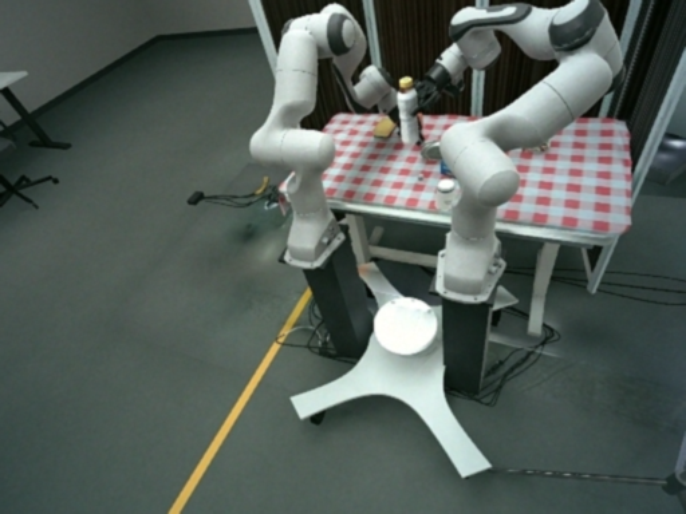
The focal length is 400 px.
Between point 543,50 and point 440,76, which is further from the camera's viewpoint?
point 440,76

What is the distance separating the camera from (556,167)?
135.0 centimetres

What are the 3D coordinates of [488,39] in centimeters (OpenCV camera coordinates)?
(41.8, -62.5, 113.8)

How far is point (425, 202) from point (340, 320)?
57.7 centimetres

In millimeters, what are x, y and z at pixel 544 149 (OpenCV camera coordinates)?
(712, -381, 1400)

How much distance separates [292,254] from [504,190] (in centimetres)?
68.0

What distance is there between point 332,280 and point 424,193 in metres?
0.443

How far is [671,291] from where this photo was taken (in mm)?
1723

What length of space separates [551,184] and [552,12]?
0.529 meters

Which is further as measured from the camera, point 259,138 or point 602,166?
point 602,166

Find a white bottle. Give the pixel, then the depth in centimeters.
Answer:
[410,99], 126.5 centimeters

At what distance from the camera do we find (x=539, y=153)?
142.0cm

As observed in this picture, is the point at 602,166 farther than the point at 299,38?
Yes

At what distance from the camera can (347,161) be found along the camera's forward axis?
162.3cm

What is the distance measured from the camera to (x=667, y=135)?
90.28 inches

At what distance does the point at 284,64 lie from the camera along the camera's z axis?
1.018m

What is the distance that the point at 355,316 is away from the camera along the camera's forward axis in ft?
5.235

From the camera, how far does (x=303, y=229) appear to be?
1.227 meters

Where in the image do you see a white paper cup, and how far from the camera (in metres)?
(444, 205), 1.299 metres
